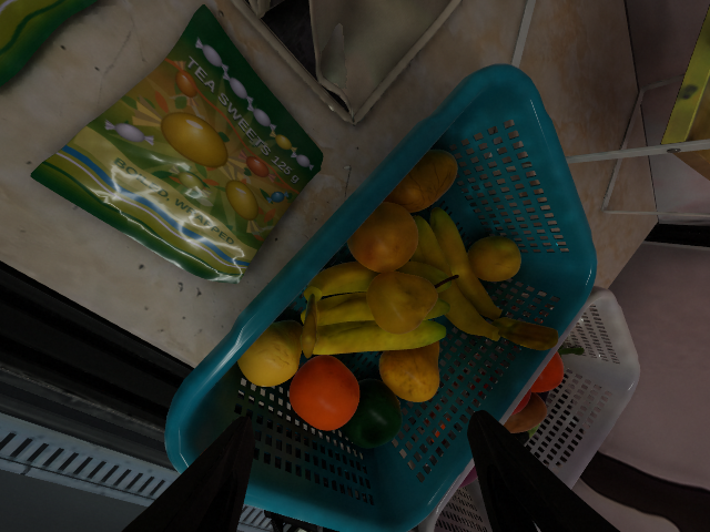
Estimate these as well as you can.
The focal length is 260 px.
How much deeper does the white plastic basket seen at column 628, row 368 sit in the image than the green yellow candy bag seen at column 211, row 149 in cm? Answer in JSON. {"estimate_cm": 19.5}
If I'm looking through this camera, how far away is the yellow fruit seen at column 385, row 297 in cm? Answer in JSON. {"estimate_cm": 21.3}
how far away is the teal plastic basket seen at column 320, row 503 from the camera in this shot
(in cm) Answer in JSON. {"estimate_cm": 20.0}
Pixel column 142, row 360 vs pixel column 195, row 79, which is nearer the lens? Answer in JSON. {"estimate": "pixel column 195, row 79"}
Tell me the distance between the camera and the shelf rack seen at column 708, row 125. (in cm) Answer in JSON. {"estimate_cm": 18.5}
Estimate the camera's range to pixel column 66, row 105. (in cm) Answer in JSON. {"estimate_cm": 17.5}
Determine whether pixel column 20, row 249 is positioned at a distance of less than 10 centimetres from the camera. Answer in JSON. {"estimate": false}
